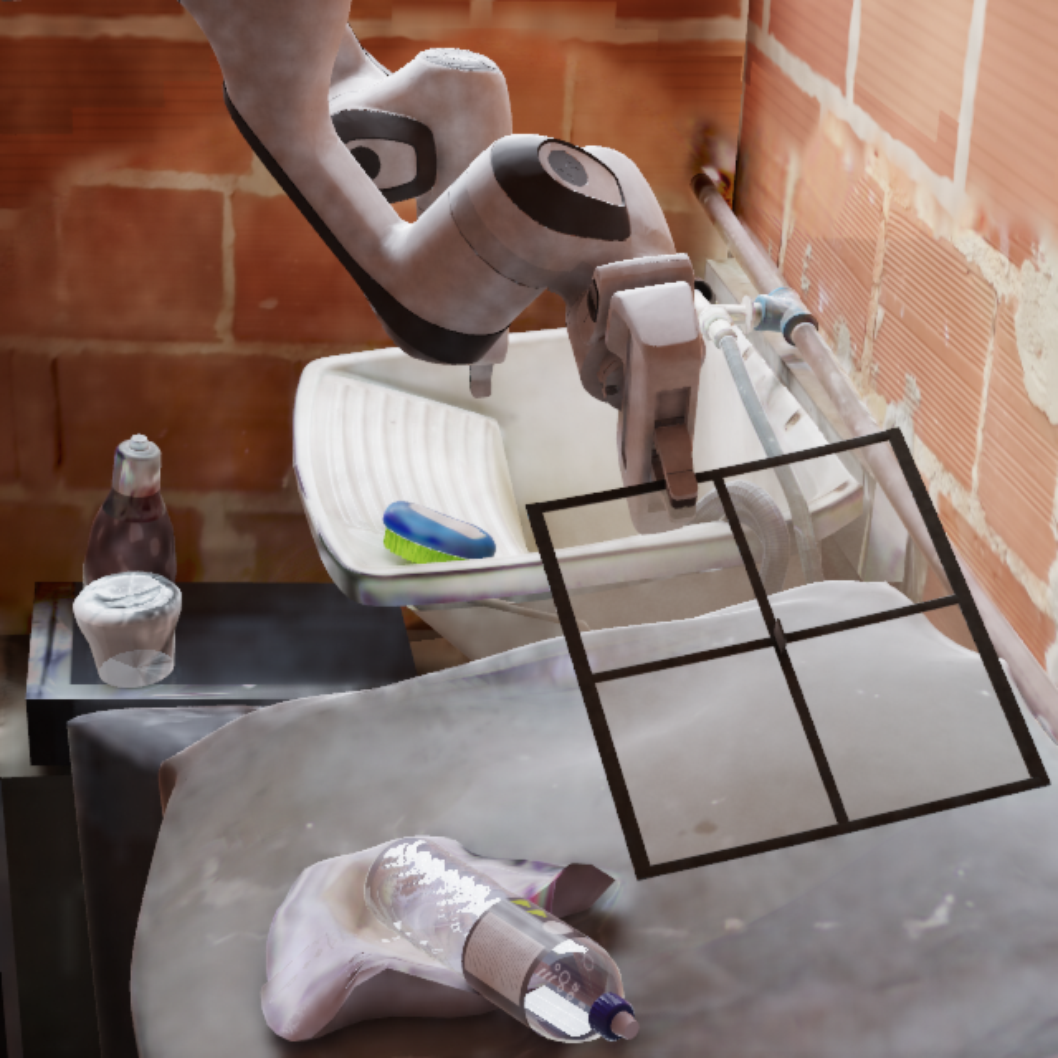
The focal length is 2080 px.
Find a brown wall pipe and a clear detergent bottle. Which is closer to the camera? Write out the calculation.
Brown wall pipe: at (799, 333), depth ~ 205.3 cm
Clear detergent bottle: at (425, 878), depth ~ 125.5 cm
Depths: 125.5 < 205.3
Answer: clear detergent bottle
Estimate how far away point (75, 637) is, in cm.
232.1
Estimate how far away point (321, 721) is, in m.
1.524
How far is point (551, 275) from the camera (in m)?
1.401
